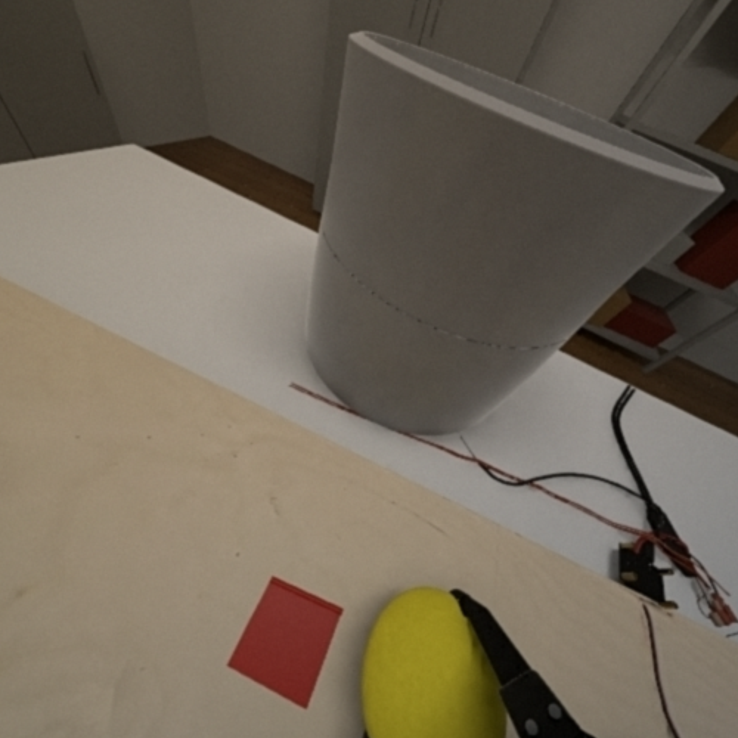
If I'm looking through this camera, how far away is the large grey container seen at (462, 189)? Around 5.0 inches
How far from the camera would you say the surface at (90, 294) is? Around 11.5 inches
Depth to the surface at (244, 238), please. Around 16.2 inches
Of the surface at (536, 703) and the red square seen at (279, 654), which one is farther from the camera? The red square seen at (279, 654)
camera to the surface at (371, 192) distance pls Around 6.2 inches
what is distance of the surface at (591, 307) to the camera Around 7.1 inches
Now find how far the large grey container seen at (462, 189) is from the red square seen at (279, 654). Around 10.3 inches
